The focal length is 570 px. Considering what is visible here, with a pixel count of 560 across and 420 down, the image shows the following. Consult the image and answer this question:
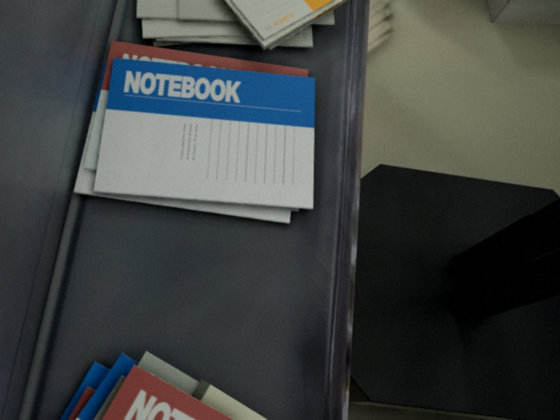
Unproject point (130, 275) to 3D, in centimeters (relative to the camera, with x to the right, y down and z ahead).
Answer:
(-16.4, 7.2, 62.5)

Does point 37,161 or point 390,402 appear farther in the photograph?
point 390,402

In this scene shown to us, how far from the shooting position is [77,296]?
610 mm

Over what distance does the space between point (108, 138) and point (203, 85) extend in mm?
130

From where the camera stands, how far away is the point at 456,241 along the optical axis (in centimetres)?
149.9

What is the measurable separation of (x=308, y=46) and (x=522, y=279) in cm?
69.3

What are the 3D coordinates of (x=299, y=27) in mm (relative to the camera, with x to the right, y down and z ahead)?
(24, -229, 721)

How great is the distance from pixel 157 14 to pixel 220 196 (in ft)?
0.829

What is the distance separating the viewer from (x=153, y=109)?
67.3cm

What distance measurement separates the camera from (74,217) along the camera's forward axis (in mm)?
637

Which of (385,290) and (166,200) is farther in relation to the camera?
(385,290)

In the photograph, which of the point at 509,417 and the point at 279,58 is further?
the point at 509,417

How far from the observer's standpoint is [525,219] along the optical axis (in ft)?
3.826

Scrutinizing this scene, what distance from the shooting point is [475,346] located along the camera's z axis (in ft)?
4.644

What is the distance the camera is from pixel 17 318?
521mm

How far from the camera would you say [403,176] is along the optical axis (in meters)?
1.537

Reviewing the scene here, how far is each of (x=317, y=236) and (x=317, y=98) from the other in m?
0.182
